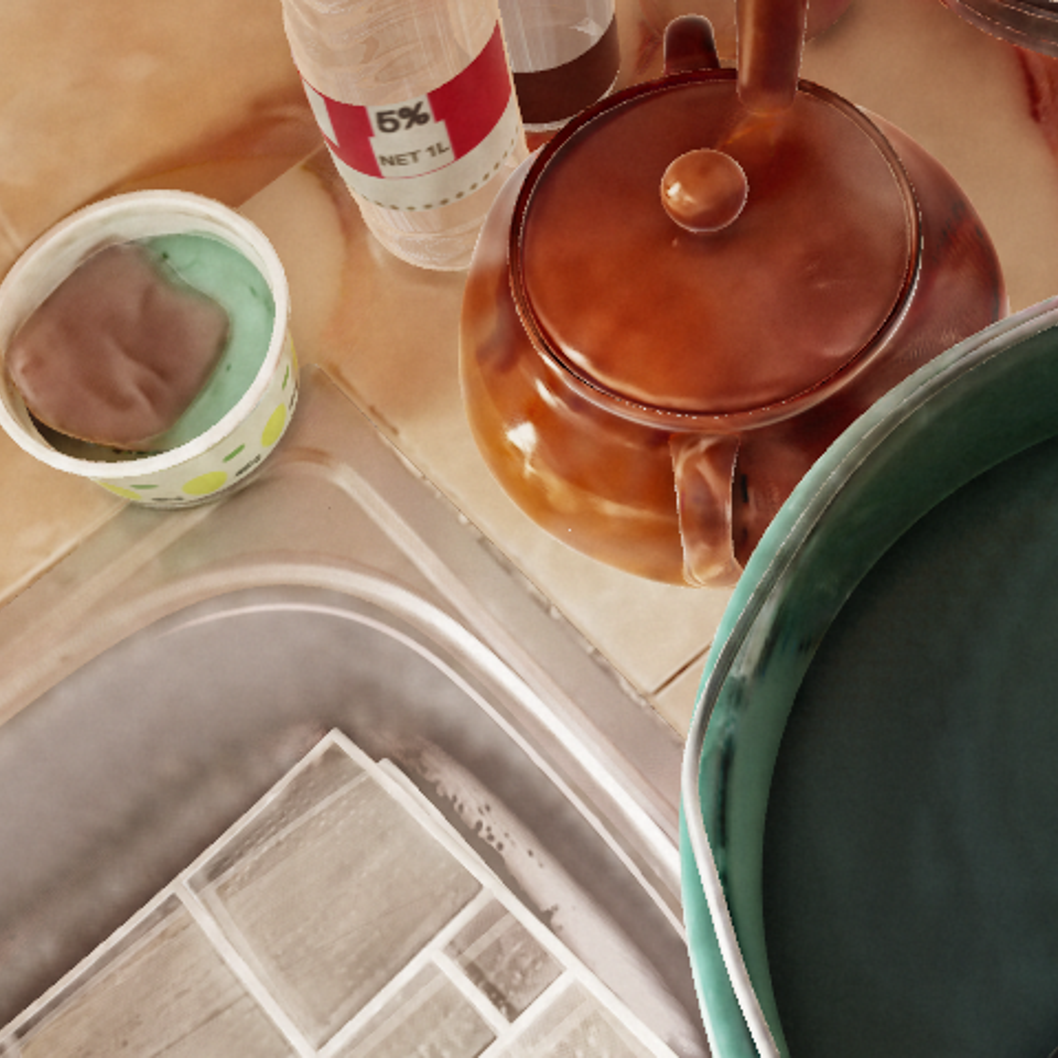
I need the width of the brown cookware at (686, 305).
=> About 5.4 inches, judging by the image.
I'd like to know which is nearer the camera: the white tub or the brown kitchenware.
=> Pretty sure it's the brown kitchenware.
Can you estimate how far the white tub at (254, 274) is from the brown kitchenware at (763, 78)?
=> About 9.1 inches apart.
